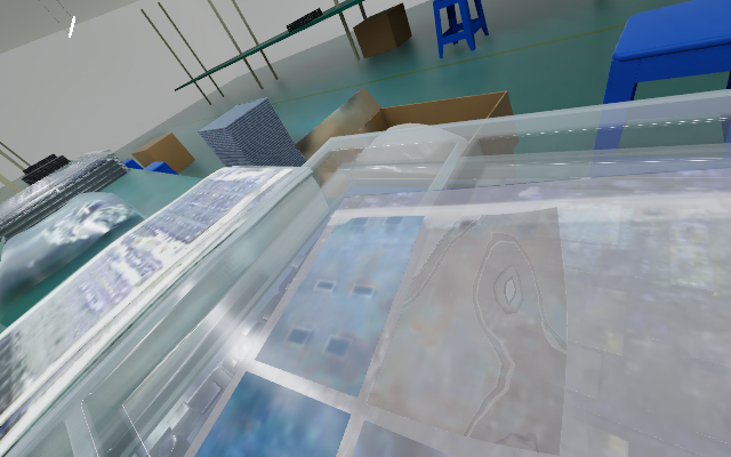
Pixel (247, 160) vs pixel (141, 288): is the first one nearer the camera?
No.

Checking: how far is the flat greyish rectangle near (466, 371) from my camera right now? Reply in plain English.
The distance between the lens and the flat greyish rectangle near (466, 371) is 5.6 cm.

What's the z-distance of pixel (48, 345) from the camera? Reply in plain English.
From the viewpoint of this photo, pixel (48, 345) is 18.5 cm away.

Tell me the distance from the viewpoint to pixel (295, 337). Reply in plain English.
The range from the camera to pixel (295, 337) is 7.8 cm.

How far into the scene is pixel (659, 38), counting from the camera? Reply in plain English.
From where the picture was taken, pixel (659, 38) is about 70.2 cm away.

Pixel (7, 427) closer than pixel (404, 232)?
No.

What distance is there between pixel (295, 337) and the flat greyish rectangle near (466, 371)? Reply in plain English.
The segment joining pixel (295, 337) and the flat greyish rectangle near (466, 371) has a length of 4.4 cm.

